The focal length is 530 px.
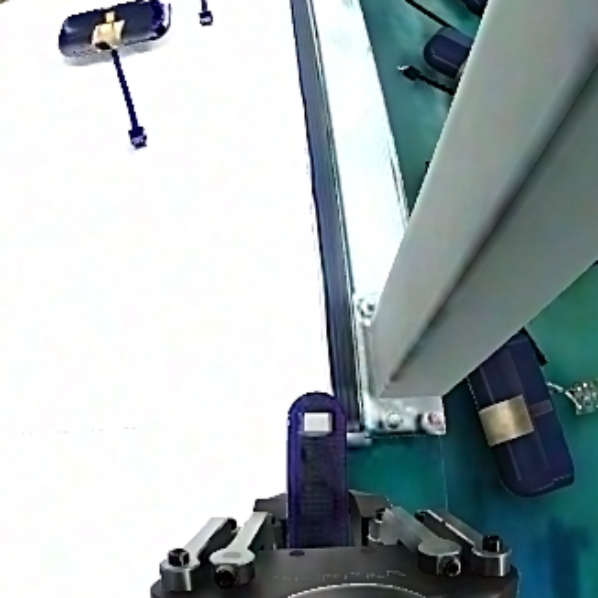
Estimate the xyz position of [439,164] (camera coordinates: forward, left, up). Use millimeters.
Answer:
(146, -40, 40)

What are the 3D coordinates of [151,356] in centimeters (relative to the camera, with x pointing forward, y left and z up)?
(27.9, 8.1, -3.0)

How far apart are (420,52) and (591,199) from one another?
1.288ft

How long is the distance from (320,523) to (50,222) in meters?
0.25

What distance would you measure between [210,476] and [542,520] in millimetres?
196

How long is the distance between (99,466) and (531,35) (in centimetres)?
26.3

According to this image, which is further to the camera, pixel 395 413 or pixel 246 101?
pixel 246 101

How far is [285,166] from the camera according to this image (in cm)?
33.3

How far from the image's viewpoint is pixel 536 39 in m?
0.08

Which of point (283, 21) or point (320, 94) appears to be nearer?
point (320, 94)

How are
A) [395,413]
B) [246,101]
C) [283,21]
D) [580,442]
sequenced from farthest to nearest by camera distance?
[283,21] → [246,101] → [580,442] → [395,413]

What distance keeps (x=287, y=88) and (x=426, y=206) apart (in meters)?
0.24

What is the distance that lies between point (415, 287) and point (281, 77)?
0.25m

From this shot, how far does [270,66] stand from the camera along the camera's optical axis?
0.38 meters

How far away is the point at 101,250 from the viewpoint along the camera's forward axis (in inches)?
12.13

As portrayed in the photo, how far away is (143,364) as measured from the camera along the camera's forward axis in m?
0.28

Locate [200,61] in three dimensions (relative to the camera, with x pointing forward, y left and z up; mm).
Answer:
(380, 74, 188)

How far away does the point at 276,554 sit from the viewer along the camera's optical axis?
0.13m

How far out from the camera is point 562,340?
1.040ft

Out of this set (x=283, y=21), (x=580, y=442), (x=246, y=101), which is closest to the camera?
(x=580, y=442)

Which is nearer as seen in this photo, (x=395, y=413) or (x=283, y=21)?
(x=395, y=413)

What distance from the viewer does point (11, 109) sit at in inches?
14.57

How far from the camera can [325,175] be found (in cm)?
33.0
